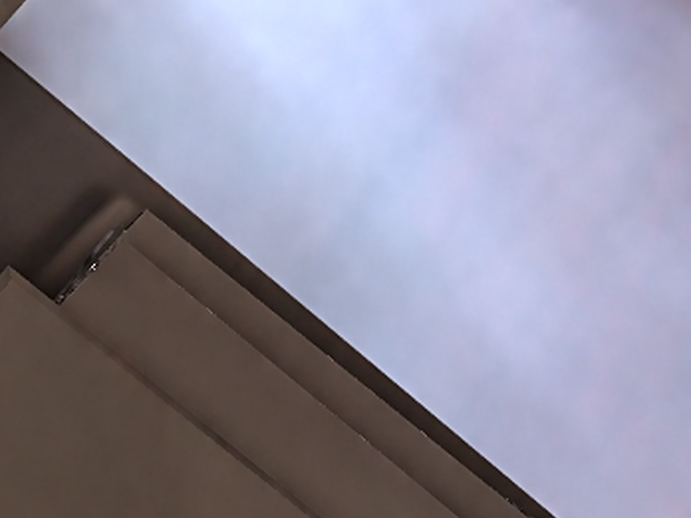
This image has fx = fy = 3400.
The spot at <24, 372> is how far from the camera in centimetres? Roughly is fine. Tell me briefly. Close to 105 centimeters.
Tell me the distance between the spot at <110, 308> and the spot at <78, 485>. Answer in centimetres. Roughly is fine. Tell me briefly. About 6 centimeters, straight-line.
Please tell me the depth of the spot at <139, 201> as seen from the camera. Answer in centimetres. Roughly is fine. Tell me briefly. Close to 110 centimeters.
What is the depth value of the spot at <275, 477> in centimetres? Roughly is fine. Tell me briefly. Depth: 105 centimeters.
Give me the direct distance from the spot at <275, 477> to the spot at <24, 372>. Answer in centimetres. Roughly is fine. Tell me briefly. That's roughly 8 centimeters.
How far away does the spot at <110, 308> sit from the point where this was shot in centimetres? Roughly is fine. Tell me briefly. Estimated at 107 centimeters.
